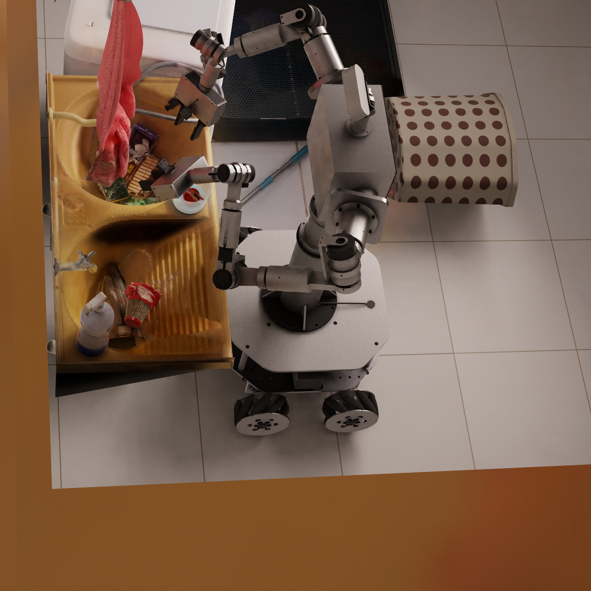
The distance from the tap @ (59, 267) to the open purple box @ (136, 135) is 0.73 m.
From where the picture was taken, the open purple box @ (136, 135) is about 4.33 m away.
Relative to the camera, the tap @ (59, 267) sits at a depth of 3.75 m.
The distance between the lens and the pink towel @ (111, 132) is 3.70 m.
The camera's distance to the red pleated filter @ (139, 303) comes out to 3.93 m.
Along the camera's viewing axis, point (283, 87) is 5.35 m out.
Checking point (498, 419) against the white bottle @ (94, 322), the farther from the camera turns out to be point (498, 419).
